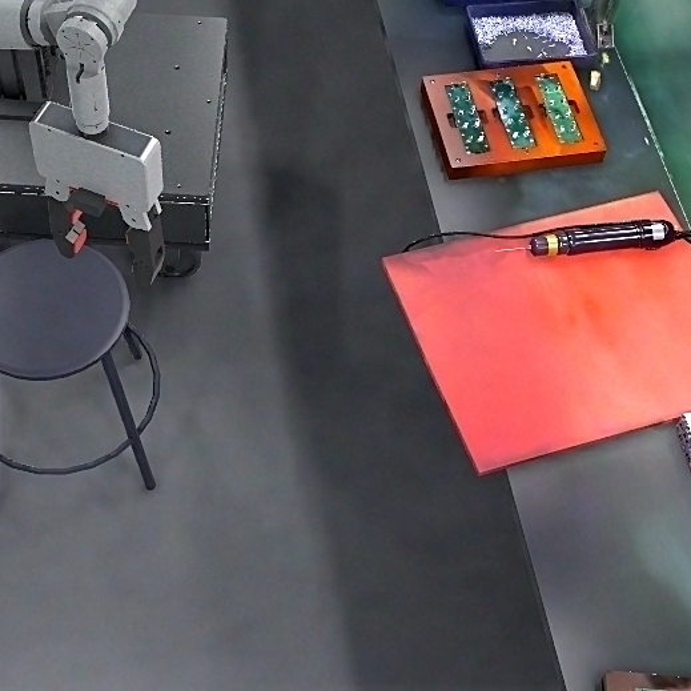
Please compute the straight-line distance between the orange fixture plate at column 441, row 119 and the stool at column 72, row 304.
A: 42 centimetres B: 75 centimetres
B
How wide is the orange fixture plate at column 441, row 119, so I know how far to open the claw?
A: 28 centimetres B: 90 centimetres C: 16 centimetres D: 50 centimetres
A
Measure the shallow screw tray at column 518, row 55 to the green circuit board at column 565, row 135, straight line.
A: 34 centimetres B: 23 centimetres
B
